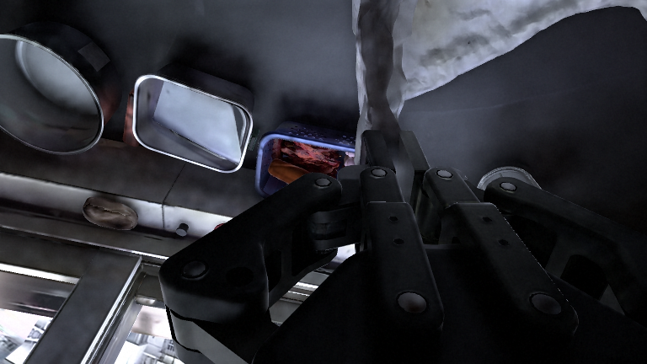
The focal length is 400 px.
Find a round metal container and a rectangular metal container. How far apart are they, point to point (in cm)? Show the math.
Round metal container: pixel (50, 67), depth ~ 48.1 cm
Rectangular metal container: pixel (158, 134), depth ~ 48.9 cm
Offset across the image ~ 14.7 cm
Depth offset = 48.9 - 48.1 = 0.8 cm
Total distance = sqrt(offset across the image**2 + depth offset**2) = sqrt(14.7**2 + 0.8**2) = 14.7 cm
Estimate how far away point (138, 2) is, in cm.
42.5
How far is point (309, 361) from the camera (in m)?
0.071
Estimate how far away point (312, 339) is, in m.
0.075
